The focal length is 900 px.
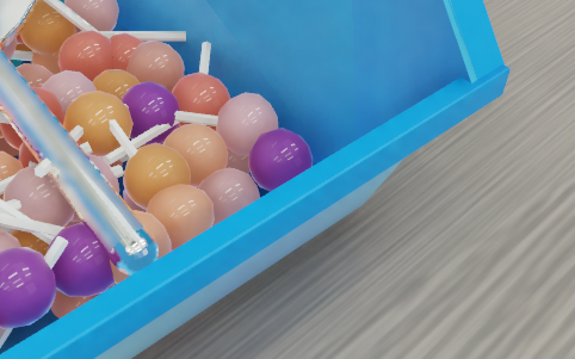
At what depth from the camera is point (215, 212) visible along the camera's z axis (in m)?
0.203

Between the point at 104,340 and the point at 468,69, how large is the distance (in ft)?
0.301

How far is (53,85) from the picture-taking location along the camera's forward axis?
0.215 metres

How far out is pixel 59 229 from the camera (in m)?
0.184

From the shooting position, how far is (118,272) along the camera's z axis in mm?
181

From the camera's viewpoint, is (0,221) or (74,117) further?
(74,117)

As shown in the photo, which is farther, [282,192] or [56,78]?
[56,78]

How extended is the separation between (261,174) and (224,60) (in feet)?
0.135

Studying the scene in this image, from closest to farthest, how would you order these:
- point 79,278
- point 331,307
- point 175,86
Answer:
point 79,278 → point 331,307 → point 175,86

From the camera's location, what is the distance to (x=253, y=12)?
0.722 ft

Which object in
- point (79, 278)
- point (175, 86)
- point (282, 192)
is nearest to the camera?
point (282, 192)

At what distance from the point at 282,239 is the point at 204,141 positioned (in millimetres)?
38

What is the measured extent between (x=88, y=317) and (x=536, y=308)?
118 mm

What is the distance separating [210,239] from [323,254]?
7.7 cm

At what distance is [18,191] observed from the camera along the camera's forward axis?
186 millimetres

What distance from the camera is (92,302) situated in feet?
0.429

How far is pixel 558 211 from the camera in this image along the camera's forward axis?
23.5 centimetres

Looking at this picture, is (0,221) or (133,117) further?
(133,117)

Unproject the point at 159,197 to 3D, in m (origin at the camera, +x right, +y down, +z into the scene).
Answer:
(-0.028, 0.004, 0.197)

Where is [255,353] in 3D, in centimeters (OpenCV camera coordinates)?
(-0.7, 3.7, 19.2)

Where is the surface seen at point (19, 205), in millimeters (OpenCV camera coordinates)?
(-56, 5, 186)

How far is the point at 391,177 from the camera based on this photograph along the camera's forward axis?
23.9 centimetres

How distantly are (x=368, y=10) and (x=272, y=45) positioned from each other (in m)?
0.035
